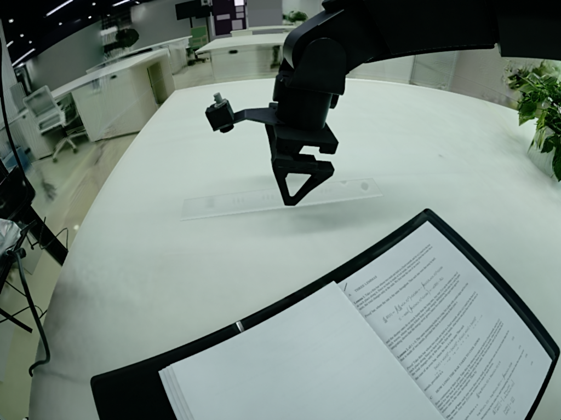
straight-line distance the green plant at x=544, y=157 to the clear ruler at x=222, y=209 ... 0.875 m.
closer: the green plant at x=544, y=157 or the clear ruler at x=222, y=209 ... The clear ruler.
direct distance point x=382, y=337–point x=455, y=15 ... 0.285 m.
